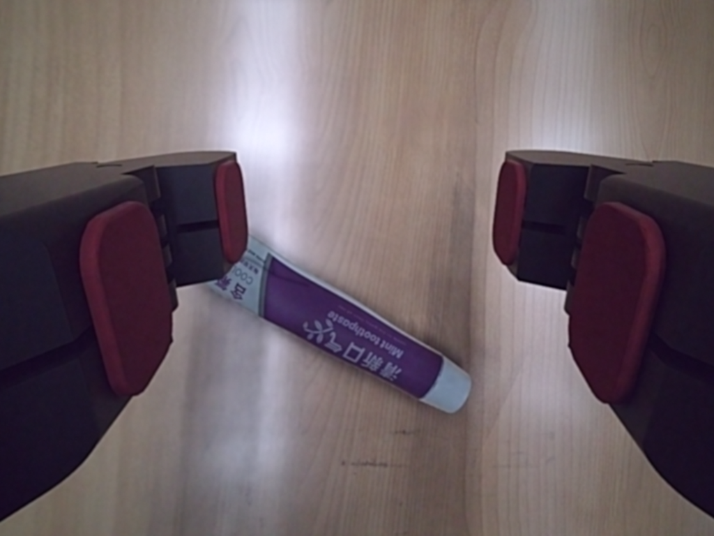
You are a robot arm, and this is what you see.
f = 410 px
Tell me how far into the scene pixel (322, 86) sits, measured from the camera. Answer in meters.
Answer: 0.249 m
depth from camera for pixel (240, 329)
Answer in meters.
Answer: 0.242 m
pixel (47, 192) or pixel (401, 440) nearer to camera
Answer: pixel (47, 192)
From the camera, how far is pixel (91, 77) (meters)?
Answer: 0.229 m
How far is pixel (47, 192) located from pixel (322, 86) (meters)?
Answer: 0.206 m
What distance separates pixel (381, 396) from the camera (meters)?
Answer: 0.255 m
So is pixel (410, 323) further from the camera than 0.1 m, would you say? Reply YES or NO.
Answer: YES
